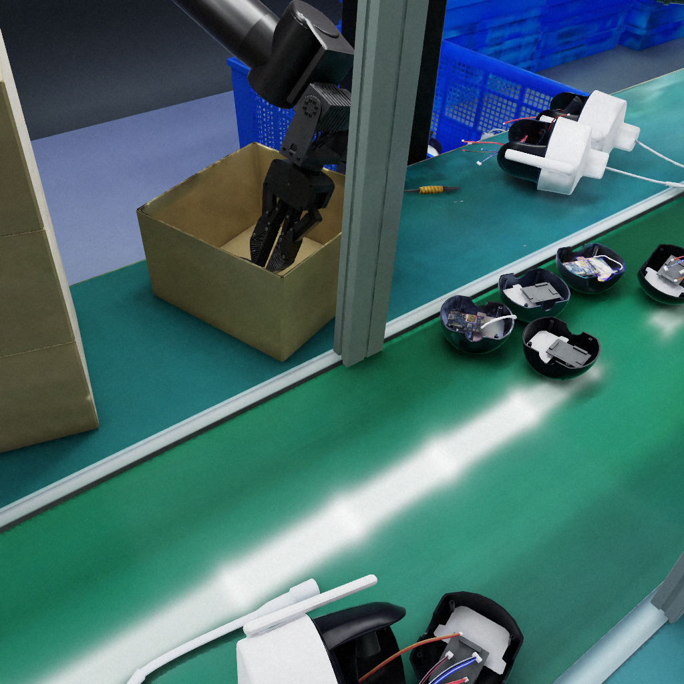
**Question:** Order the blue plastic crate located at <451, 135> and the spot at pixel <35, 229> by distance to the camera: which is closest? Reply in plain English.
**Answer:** Out of the blue plastic crate located at <451, 135> and the spot at pixel <35, 229>, closest to the camera is the spot at pixel <35, 229>.

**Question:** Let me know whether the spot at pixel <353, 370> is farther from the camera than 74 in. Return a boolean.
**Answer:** False

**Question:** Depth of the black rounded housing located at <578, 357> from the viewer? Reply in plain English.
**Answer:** The distance from the camera to the black rounded housing located at <578, 357> is 41.6 in.

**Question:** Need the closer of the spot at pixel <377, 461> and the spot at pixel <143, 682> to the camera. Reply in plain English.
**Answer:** Of the two, the spot at pixel <377, 461> and the spot at pixel <143, 682>, the one nearest the camera is the spot at pixel <143, 682>.

